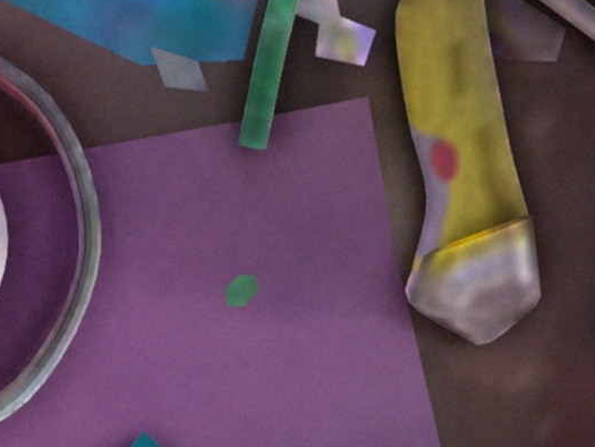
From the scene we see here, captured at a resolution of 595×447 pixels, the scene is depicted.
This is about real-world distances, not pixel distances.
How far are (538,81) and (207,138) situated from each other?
78 mm

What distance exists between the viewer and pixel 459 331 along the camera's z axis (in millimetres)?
223

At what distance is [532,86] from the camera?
9.23 inches

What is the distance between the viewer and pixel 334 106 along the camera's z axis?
22.5cm

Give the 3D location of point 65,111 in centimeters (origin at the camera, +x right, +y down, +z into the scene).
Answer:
(-5.0, -2.4, 21.5)

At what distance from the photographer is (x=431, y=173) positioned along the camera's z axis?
8.62 inches

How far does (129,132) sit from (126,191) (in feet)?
0.04

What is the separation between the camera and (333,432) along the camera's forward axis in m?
0.22

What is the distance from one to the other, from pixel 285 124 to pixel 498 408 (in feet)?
0.26

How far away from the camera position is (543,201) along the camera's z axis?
0.23m

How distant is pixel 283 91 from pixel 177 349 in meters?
0.06

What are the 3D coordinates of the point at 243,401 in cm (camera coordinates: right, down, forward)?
(-1.2, 3.8, 21.9)

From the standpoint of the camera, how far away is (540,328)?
233 millimetres

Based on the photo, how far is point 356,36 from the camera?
224mm

